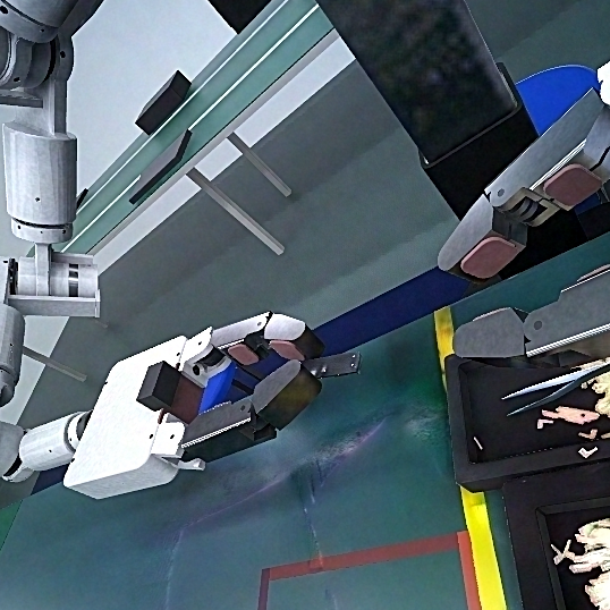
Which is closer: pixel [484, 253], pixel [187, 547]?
pixel [484, 253]
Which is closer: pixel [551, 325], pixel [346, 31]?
pixel [551, 325]
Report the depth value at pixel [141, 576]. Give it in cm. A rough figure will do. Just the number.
61
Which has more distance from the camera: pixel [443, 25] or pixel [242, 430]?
pixel [443, 25]
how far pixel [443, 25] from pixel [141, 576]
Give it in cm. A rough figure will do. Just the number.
77
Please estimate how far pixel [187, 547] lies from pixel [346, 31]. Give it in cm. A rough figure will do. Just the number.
64
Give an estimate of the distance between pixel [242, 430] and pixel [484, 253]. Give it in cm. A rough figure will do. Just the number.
24
